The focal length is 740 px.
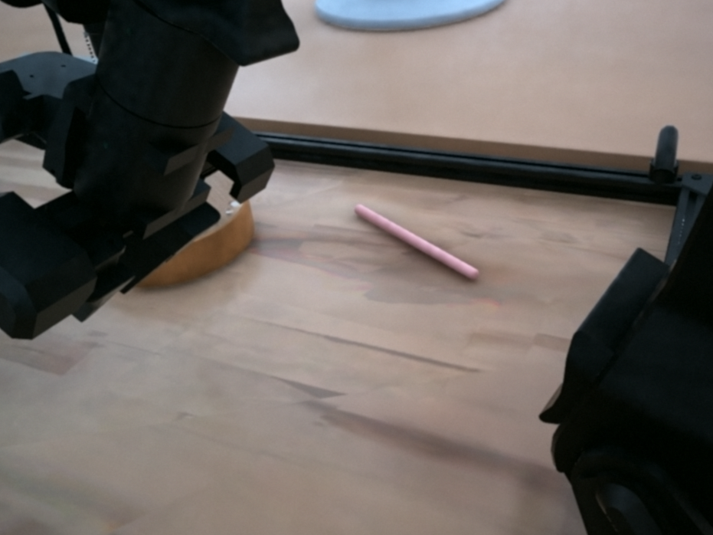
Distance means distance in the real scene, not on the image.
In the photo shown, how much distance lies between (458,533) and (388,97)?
57.5 cm

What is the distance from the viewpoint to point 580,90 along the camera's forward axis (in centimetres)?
80.2

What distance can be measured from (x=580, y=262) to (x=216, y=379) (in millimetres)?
278

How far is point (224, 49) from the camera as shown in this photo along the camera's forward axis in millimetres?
282

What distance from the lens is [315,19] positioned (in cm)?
113.5

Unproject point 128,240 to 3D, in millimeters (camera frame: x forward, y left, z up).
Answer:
(422, 130, 15)

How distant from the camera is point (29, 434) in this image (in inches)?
18.17

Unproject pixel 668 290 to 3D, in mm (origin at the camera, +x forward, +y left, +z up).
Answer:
(213, -90, -7)

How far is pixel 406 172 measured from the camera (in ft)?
2.269

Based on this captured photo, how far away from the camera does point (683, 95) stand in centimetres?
76.3

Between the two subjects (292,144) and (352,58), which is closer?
(292,144)

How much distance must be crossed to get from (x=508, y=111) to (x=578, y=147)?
0.110 meters

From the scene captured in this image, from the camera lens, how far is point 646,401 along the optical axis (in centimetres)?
22.0

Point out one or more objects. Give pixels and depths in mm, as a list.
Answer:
- pink stick (465,270): 545 mm

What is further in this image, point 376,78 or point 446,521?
point 376,78

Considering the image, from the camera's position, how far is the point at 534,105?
2.567 ft

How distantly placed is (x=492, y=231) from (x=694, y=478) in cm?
38.7

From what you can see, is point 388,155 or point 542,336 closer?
point 542,336
